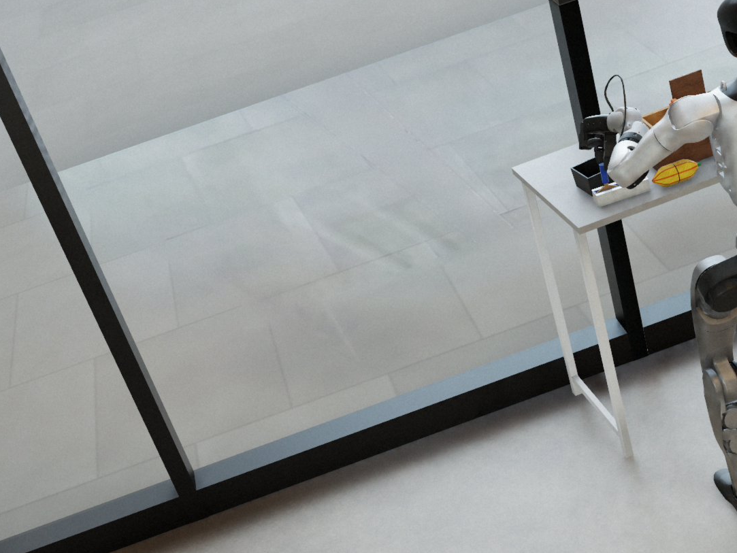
Q1. Is it more than 6 m from the camera to pixel x=423, y=464? Answer in JSON.
A1. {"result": false}

Q2. Which lies at a shorter distance from the camera: pixel x=638, y=120 or pixel x=300, y=475? Answer in JSON.
A2. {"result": "pixel x=638, y=120"}

Q3. Which has the larger distance to the camera, pixel x=672, y=143 or pixel x=711, y=505? Answer in JSON.
A3. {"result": "pixel x=711, y=505"}

Q4. What is the distance between the camera and pixel x=29, y=139? Give it in m. Answer in JSON.
A4. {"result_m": 2.92}

Q5. How far back from the lens is pixel x=156, y=486? Give it in m. Answer in JSON.
A5. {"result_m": 3.54}

